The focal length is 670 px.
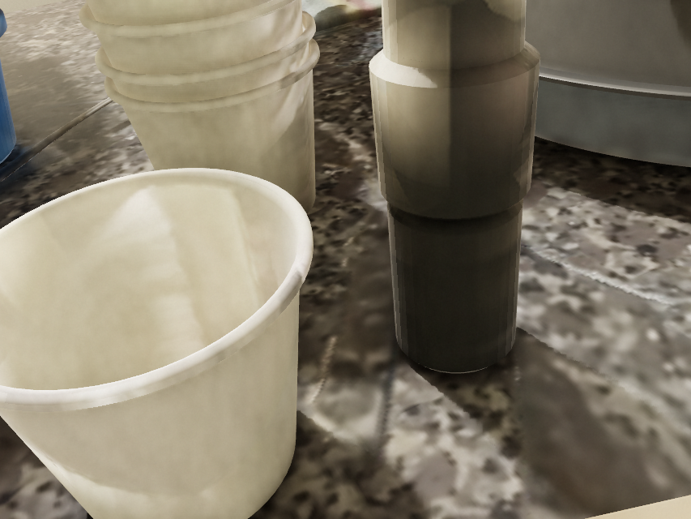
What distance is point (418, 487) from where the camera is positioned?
0.117 metres

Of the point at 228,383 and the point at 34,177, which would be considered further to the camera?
the point at 34,177

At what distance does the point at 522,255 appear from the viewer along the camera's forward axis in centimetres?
16.8

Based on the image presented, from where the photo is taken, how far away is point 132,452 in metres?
0.090

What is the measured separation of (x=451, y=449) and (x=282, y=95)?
0.092 meters

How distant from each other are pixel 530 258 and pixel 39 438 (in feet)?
0.390

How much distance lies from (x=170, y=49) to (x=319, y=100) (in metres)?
0.121

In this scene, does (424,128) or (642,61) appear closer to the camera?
(424,128)

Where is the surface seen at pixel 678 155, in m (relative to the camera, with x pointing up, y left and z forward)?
(0.028, -0.091, 0.182)

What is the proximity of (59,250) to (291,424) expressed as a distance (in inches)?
2.05

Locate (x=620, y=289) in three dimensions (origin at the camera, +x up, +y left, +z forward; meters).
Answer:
(-0.007, -0.063, 0.154)

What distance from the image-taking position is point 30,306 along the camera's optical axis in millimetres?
117

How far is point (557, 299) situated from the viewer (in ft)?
0.503

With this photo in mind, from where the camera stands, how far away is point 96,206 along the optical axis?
122 mm

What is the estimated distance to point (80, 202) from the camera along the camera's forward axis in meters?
0.121

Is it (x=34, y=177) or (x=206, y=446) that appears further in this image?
(x=34, y=177)

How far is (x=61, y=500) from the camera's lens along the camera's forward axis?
12.3 cm
